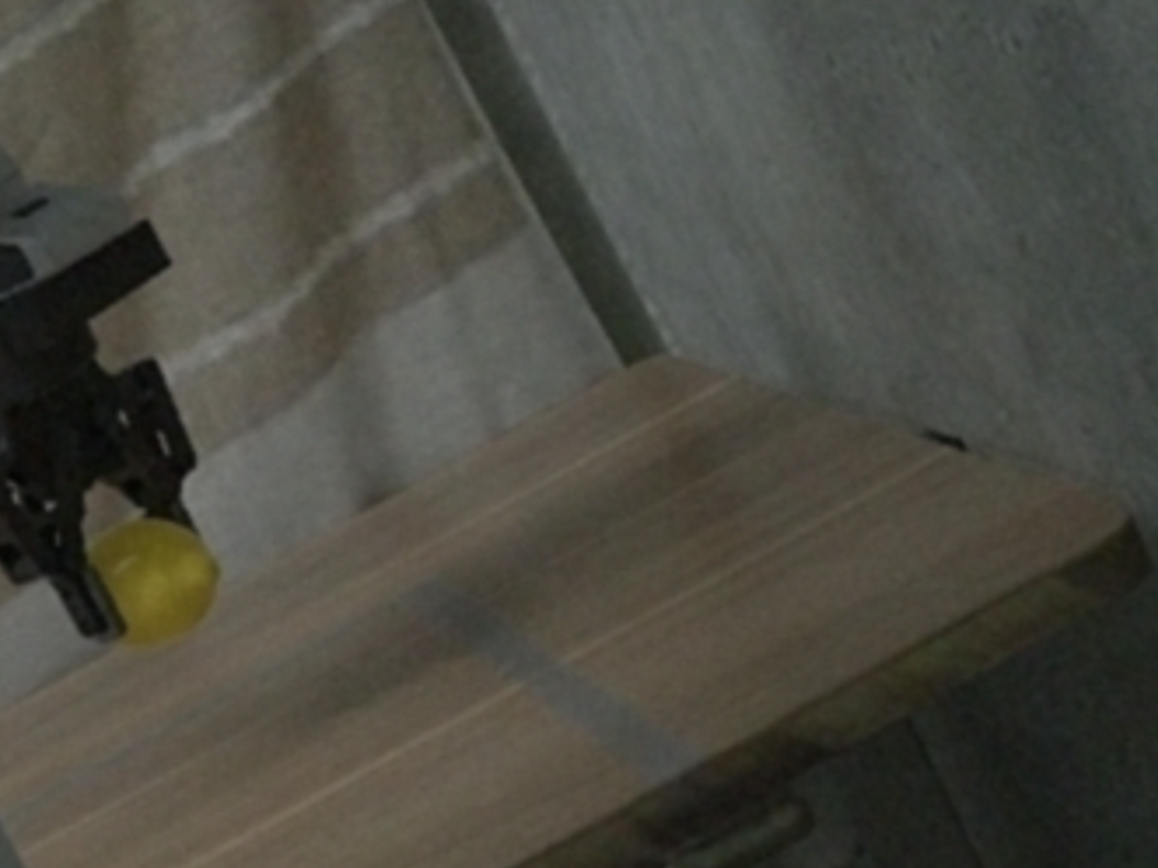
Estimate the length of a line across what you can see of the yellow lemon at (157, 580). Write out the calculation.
Physical size ≈ 6.0 cm
Opposite edges: (141, 518), (174, 640)
Apparent size = √((174 - 141)² + (640 - 518)²) = 126 px
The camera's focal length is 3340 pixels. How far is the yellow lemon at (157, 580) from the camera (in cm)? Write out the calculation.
Distance from the camera = focal length · physical size / apparent size = 3340 · 6.0 / 126 = 159.0 cm
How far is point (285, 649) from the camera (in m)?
1.810
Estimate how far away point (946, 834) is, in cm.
174.1
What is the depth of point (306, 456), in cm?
204.0
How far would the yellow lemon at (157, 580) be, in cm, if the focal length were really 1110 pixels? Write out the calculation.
Distance from the camera = focal length · physical size / apparent size = 1110 · 6.0 / 126 = 52.9 cm
